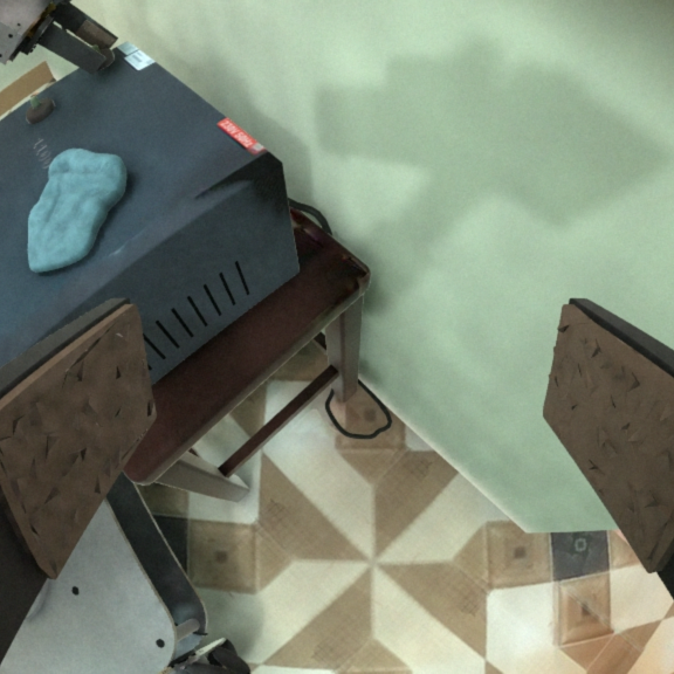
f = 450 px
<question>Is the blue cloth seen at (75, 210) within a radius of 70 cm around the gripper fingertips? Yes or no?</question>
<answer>yes</answer>
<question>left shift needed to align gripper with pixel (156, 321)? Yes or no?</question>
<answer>yes</answer>
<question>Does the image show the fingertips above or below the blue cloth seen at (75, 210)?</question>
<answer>Below</answer>
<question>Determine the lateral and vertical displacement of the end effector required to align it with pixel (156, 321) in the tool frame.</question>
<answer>16.0 cm left, then 7.9 cm down</answer>
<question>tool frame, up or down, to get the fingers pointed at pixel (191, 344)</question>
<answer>Down</answer>
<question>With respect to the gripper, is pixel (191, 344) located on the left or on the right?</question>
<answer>Left!</answer>
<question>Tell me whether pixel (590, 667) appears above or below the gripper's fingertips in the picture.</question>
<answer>Below</answer>
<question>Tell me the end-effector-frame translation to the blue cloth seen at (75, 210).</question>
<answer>20.6 cm left, then 2.1 cm up, then 23.0 cm forward</answer>
